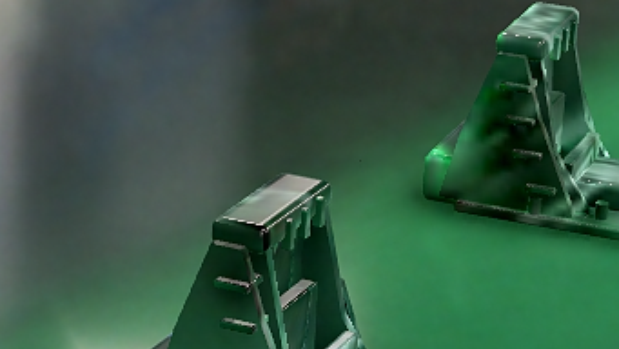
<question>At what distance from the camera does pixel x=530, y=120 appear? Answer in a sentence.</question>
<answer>It's 80.8 centimetres away.</answer>
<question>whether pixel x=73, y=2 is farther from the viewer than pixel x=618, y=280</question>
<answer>yes</answer>
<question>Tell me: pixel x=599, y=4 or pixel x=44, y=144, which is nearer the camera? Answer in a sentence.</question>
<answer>Pixel x=44, y=144 is closer.</answer>
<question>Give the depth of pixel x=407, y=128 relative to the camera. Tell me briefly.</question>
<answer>About 89.9 centimetres.</answer>
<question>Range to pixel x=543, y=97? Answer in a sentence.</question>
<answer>I'd say 81.4 centimetres.</answer>
